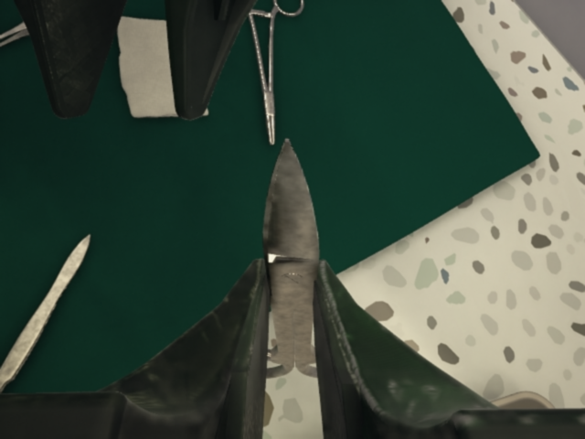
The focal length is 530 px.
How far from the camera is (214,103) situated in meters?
0.373

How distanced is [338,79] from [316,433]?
25.8 cm

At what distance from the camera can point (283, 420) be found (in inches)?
12.74

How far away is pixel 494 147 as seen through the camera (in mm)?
445

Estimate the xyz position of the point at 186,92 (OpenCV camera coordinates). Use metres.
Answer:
(-0.032, -0.038, 0.161)

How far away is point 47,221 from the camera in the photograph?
31.2cm

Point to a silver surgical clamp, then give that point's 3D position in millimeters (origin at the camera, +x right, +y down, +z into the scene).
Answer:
[270, 116], at (-16, -73, 380)

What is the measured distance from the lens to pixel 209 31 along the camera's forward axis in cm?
16.9

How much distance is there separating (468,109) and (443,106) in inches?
0.96

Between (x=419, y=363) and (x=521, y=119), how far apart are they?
0.448m

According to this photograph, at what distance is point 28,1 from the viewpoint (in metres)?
0.165

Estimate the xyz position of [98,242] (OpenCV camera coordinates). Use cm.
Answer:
(-11.6, 1.4, 31.8)

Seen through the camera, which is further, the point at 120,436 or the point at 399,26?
the point at 399,26

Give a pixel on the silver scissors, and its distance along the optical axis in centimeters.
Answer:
[286, 298], 13.5 centimeters

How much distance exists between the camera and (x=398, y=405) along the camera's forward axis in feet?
0.199

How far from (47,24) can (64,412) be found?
0.169m

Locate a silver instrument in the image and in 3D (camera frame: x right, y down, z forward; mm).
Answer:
[21, 32], at (-175, -120, 343)

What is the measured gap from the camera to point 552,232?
1.447ft

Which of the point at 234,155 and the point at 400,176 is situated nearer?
the point at 234,155

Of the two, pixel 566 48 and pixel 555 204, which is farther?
pixel 566 48
